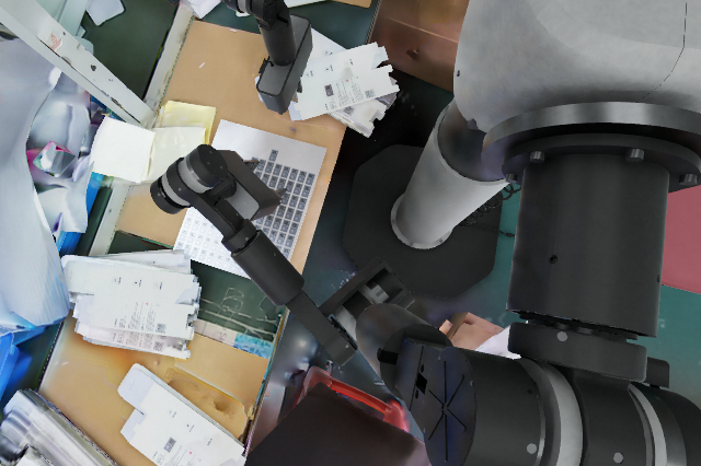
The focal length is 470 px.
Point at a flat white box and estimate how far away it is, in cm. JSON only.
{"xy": [355, 85], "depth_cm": 96.6}
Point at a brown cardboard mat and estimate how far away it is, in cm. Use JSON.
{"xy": [217, 55], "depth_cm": 104.6}
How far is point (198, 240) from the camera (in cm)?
96.5
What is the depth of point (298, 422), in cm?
118.8
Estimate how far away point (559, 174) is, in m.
0.36
